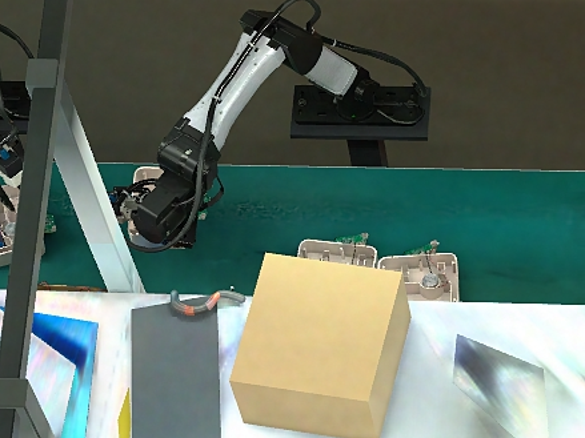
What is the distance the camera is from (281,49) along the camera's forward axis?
4851 millimetres

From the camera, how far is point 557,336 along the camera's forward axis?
14.967ft

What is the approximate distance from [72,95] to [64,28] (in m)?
2.041

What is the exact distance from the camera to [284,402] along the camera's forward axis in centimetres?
445.2

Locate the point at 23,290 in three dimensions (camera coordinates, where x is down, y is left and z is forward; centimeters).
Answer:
(8.8, 33.1, 400.2)

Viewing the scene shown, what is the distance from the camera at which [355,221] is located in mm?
5194

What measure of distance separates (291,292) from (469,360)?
0.283 meters

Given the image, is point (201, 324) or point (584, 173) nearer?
point (201, 324)

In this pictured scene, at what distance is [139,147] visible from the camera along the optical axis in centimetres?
613.9

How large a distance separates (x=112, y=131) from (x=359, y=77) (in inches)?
43.58

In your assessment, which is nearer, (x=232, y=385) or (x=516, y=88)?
(x=232, y=385)

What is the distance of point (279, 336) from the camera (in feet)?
14.575

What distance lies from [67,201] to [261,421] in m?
0.864

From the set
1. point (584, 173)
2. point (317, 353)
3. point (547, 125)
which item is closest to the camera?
point (317, 353)

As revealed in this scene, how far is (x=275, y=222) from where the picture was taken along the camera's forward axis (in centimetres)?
520.9

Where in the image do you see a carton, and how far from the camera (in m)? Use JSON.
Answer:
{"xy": [341, 332], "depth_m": 4.435}

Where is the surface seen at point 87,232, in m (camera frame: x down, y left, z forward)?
(0.018, 0.284, 4.502)

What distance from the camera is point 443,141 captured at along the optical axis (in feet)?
19.911
